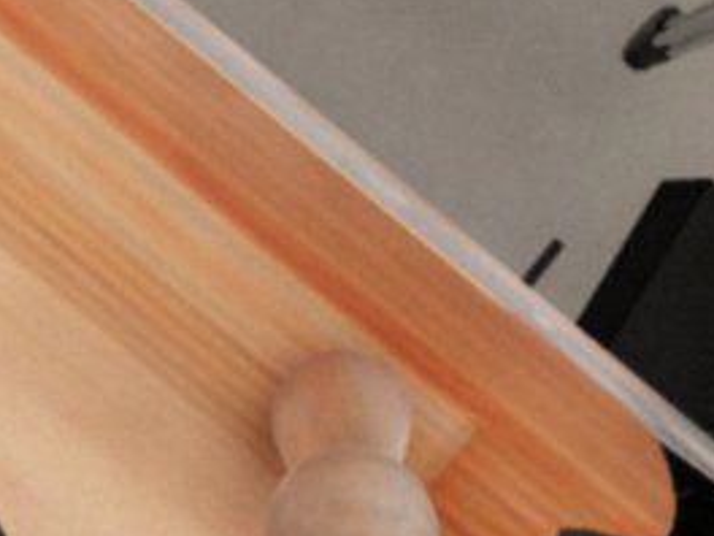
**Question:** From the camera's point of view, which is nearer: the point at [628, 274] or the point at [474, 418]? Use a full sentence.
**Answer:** In the comparison between the point at [628, 274] and the point at [474, 418], the closer to the camera is the point at [474, 418].

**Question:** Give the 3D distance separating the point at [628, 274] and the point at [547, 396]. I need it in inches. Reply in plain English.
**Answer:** Straight-line distance, the point at [628, 274] to the point at [547, 396]: 21 inches.

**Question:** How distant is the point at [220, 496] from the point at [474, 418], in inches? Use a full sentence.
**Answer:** The direct distance between the point at [474, 418] and the point at [220, 496] works out to 2 inches.

